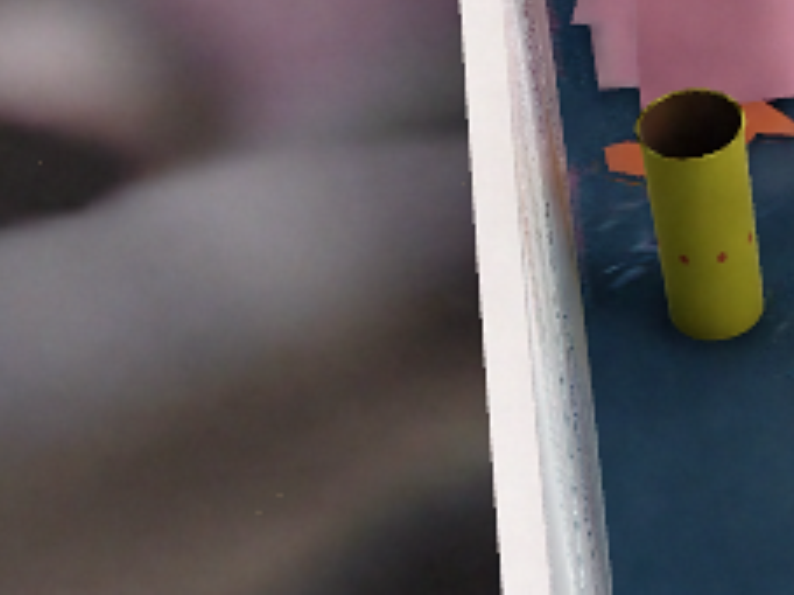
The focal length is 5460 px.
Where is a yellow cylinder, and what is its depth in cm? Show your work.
Location: (687, 211)
Edges: (686, 87), (713, 339)
Apparent size = √((713 - 686)² + (339 - 87)²) = 253 px
Real size ≈ 18.0 cm
Distance from the camera = focal length × real size / apparent size = 5460 × 18.0 / 253 = 388.5 cm
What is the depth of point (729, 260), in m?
3.707
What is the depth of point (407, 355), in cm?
376.4
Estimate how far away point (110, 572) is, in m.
3.622
